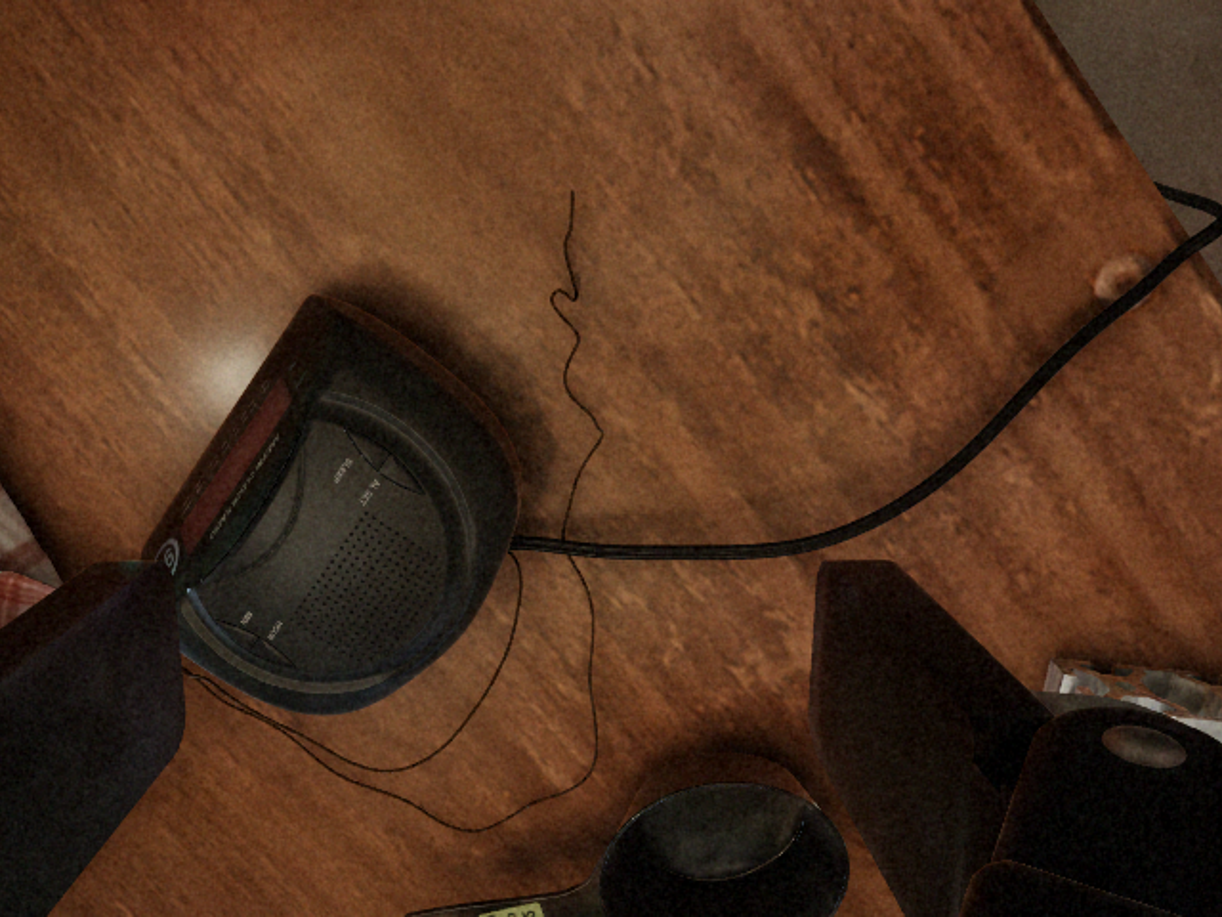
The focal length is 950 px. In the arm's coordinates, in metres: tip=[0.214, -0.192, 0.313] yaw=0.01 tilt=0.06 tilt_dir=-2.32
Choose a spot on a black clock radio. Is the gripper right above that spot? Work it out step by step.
Black clock radio: pixel (373, 579)
Spot straight below the gripper: (575, 334)
Offset right in the picture ≈ -0.064 m
Offset up in the picture ≈ -0.072 m
Picture right, in the arm's axes = (cos(yaw), sin(yaw)) = (cos(0.01), sin(0.01)) = (1.000, 0.010)
Picture up, in the arm's axes = (-sin(yaw), cos(yaw)) = (-0.010, 1.000)
Move = offset right * picture right + offset up * picture up = -0.064 * (1.000, 0.010) + (-0.072) * (-0.010, 1.000) = (-0.063, -0.073) m
Target = tip + move = (0.214, -0.192) + (-0.063, -0.073) = (0.151, -0.265) m
Length of the move = sqrt((-0.063)^2 + (-0.073)^2) = 0.096 m
Lined up (within 0.02 m)? 0.096 >= 0.02, so no
